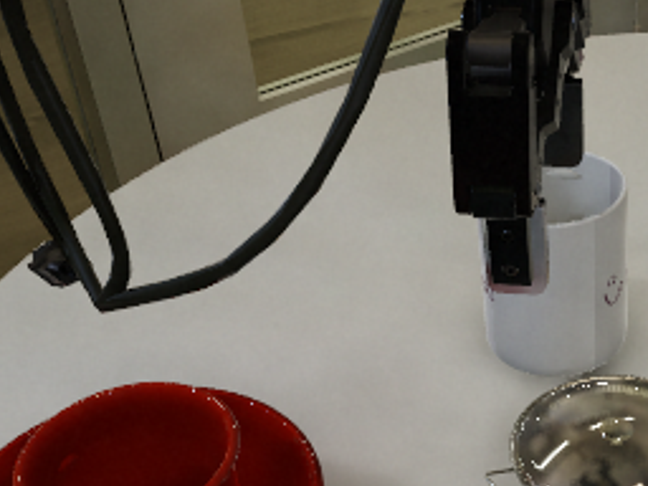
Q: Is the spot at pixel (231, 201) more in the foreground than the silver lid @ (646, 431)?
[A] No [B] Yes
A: A
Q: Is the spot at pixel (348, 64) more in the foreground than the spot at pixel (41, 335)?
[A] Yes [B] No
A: B
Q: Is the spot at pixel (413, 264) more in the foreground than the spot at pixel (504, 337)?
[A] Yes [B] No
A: B
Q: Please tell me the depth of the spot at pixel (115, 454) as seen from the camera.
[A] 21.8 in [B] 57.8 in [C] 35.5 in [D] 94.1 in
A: A
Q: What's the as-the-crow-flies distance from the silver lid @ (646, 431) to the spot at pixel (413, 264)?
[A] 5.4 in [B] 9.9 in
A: B
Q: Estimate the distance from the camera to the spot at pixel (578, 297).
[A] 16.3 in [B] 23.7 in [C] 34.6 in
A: B
